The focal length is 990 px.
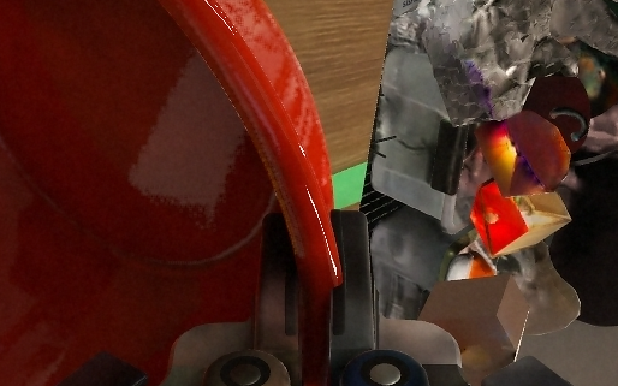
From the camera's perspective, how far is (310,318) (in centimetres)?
15.6

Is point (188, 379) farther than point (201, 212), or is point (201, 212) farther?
point (201, 212)

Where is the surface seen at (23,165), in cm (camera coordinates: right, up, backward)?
(-7.2, 0.7, -25.1)

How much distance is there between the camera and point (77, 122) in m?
0.232

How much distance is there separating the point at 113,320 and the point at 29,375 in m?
0.024

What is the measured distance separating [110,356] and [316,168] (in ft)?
0.162

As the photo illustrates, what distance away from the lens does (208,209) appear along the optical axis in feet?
0.742

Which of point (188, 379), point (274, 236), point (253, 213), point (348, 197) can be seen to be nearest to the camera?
point (188, 379)

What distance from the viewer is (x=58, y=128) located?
0.236 m

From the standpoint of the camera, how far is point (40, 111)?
0.236 meters

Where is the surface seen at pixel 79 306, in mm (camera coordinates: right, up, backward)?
(-58, -28, -249)

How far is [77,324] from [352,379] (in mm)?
133

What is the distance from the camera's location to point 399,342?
0.145 m

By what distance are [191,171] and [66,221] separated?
0.048 metres

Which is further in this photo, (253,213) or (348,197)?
(348,197)

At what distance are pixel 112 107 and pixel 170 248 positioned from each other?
3.8 cm

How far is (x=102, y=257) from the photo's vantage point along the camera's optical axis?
0.822ft

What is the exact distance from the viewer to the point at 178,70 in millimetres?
209

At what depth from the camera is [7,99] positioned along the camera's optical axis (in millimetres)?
240

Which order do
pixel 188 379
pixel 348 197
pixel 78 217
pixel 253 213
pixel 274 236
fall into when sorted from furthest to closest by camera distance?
pixel 348 197
pixel 78 217
pixel 253 213
pixel 274 236
pixel 188 379

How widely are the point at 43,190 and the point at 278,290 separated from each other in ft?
0.392

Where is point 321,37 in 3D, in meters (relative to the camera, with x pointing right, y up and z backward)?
(0.006, 0.074, -0.475)

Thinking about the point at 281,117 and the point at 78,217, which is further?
the point at 78,217
